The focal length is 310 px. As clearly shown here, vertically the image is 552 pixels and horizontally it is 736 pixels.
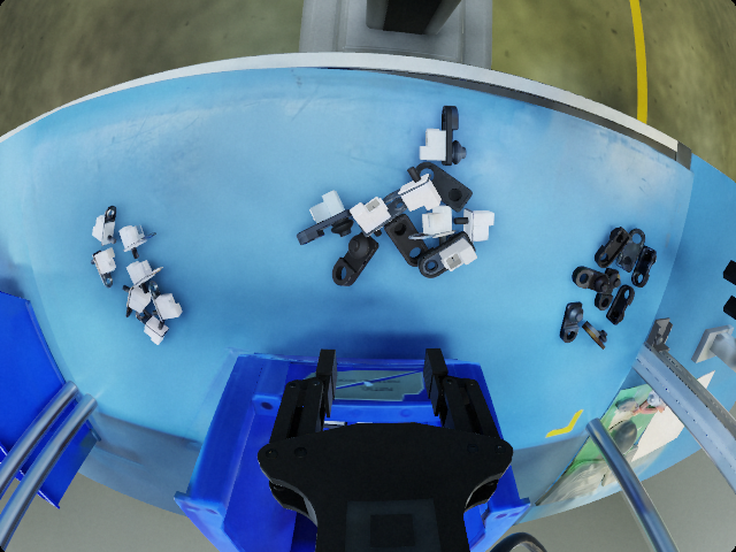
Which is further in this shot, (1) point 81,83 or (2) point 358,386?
(1) point 81,83

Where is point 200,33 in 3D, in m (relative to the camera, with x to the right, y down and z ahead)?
(-0.605, -0.875, 0.785)

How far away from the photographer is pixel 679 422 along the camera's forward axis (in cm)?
42.7

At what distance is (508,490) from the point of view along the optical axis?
13.8cm

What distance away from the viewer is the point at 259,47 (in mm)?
831

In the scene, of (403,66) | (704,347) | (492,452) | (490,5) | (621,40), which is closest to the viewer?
(492,452)

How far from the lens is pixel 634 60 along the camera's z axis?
2.589 ft

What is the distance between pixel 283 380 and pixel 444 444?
14.1cm

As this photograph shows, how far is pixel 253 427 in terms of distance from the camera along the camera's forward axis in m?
0.230

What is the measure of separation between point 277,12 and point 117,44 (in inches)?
28.43

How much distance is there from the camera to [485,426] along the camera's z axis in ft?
0.353

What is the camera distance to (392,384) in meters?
0.211

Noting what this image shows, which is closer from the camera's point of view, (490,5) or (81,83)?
(490,5)

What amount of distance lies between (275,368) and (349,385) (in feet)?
0.184

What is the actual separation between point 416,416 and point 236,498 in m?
0.145

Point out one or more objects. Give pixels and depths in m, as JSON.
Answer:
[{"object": "black white component", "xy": [439, 142], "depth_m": 0.208}]

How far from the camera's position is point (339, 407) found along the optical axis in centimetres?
19.3

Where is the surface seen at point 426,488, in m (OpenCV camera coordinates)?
(0.018, 0.066, 0.082)
